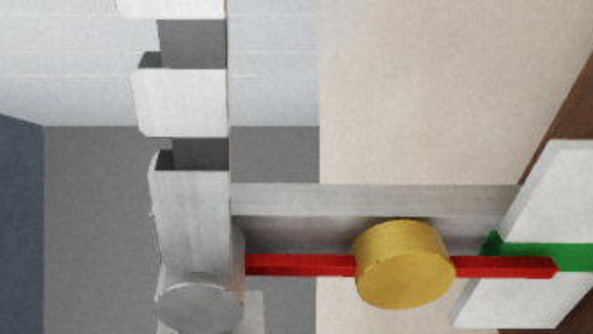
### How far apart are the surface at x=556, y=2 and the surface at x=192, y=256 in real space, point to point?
152 mm

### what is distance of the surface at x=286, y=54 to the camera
1979 mm

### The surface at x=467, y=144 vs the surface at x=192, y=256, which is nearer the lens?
the surface at x=192, y=256

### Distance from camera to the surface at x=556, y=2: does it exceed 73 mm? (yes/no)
yes

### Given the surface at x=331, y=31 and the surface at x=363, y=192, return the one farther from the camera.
the surface at x=331, y=31

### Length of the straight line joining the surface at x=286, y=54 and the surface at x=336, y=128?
1565 mm

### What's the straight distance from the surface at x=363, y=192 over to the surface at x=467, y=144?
121 mm

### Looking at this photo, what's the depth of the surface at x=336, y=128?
494 mm

